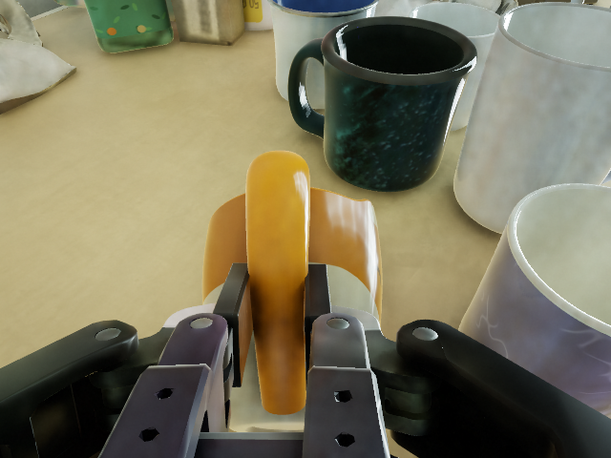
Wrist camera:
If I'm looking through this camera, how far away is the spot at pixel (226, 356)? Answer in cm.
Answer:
9.9 cm
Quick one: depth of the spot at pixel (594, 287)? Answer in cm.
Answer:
20.7 cm
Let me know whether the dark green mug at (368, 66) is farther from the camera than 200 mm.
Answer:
yes
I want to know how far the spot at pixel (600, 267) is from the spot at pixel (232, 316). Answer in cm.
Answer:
18.4 cm
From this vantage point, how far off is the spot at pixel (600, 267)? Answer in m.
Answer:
0.200 m
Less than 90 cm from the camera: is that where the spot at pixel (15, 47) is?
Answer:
yes
